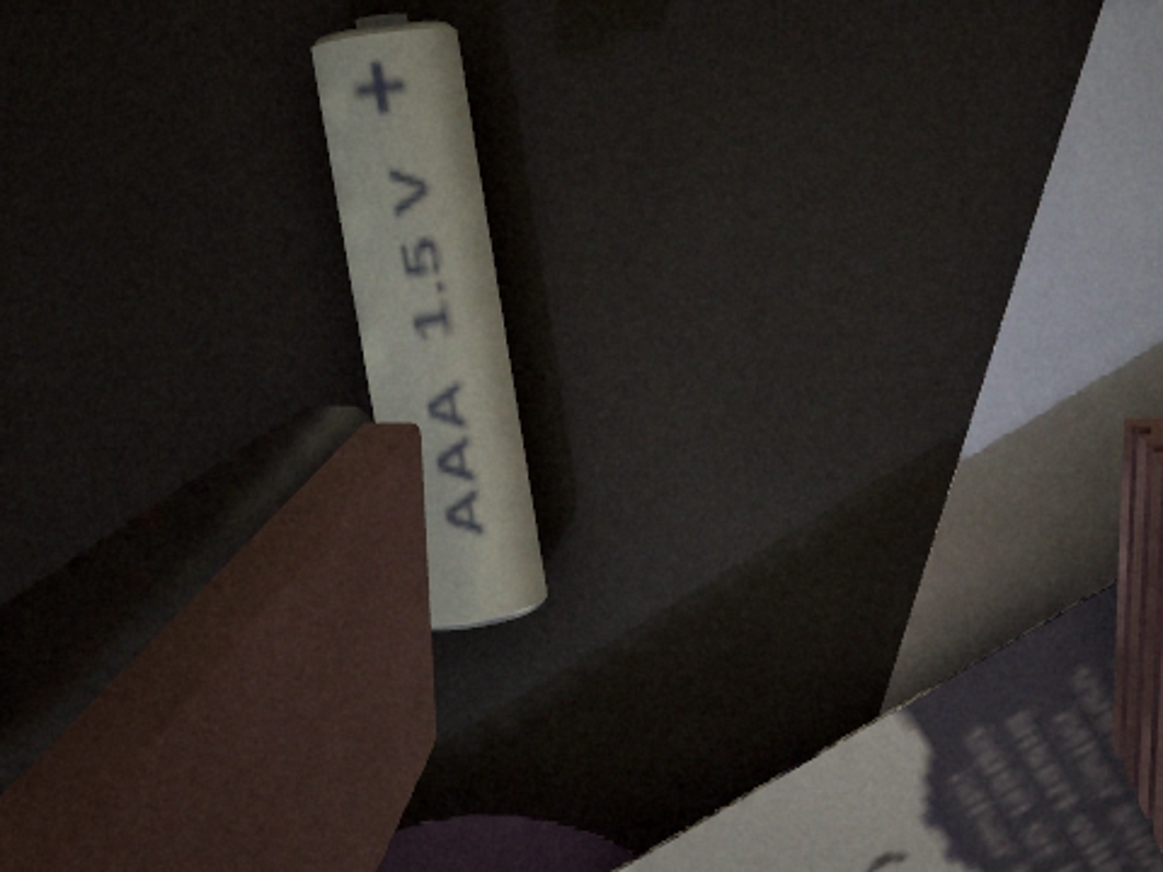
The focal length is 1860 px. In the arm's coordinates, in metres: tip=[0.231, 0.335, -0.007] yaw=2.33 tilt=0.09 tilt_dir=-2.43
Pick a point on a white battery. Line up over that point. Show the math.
White battery: at (480, 463)
Spot straight below the gripper: (771, 478)
Error right in the picture ≈ -0.021 m
Error up in the picture ≈ 0.003 m
Picture right, in the arm's axes = (cos(yaw), sin(yaw)) = (cos(2.33), sin(2.33)) = (-0.688, 0.725)
Picture up, in the arm's axes = (-sin(yaw), cos(yaw)) = (-0.725, -0.688)
Move = error right × picture right + error up × picture up = -0.021 × (-0.688, 0.725) + 0.003 × (-0.725, -0.688) = (0.012, -0.017) m
New position = tip + move = (0.231, 0.335) + (0.012, -0.017) = (0.243, 0.318) m
Length of the move = √(0.012² + (-0.017)²) = 0.021 m
Lined up to begin with (within 0.02 m)? 0.021 ≥ 0.02, so no
